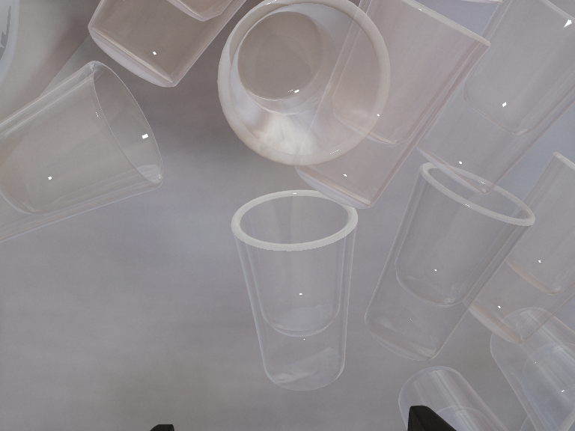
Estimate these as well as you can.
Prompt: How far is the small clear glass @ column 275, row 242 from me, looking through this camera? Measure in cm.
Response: 18.6 centimetres.

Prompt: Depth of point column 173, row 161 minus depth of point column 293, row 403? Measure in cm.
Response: -3.6 centimetres.

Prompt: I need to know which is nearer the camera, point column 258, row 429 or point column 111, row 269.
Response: Point column 111, row 269.

